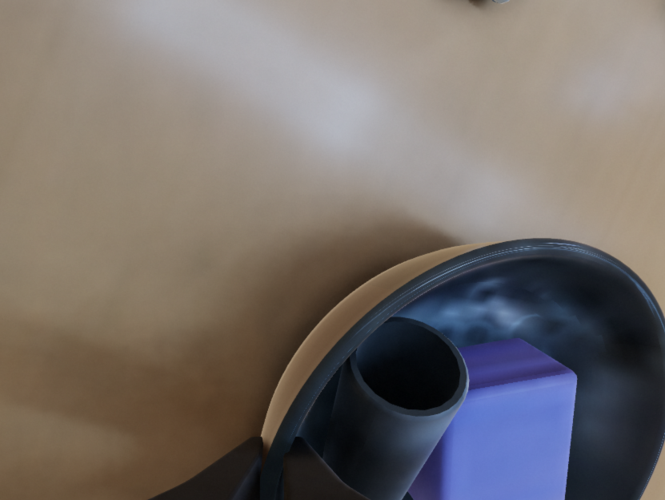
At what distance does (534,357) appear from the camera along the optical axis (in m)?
0.115

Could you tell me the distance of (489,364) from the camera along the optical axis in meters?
0.113

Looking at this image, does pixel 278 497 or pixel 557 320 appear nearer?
pixel 278 497

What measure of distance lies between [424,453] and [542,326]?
0.153 feet

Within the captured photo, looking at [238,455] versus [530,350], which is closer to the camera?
[238,455]

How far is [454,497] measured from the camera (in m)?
0.107

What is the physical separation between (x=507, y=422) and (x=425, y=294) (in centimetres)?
2.8

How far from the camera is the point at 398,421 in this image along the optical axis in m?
0.085

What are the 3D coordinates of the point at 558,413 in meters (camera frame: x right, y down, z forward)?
(0.042, 0.031, 0.110)

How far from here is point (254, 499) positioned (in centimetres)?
8.3

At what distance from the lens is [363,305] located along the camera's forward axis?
9.4cm

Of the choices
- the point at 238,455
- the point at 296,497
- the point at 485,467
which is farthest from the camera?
the point at 485,467

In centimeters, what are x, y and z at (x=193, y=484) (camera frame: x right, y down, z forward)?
(-1.7, 2.9, 7.0)

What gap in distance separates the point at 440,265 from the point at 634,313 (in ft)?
0.163

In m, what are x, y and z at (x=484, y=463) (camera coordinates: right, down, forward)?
(0.028, 0.039, 0.107)

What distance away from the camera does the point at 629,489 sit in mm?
129

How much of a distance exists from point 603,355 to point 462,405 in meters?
0.043

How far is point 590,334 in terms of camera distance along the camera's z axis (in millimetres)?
125

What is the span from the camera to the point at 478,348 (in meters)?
0.119

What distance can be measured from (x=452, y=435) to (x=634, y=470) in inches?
2.09

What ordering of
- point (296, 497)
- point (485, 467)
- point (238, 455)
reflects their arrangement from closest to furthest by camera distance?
point (296, 497), point (238, 455), point (485, 467)

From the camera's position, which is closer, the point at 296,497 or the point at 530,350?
the point at 296,497
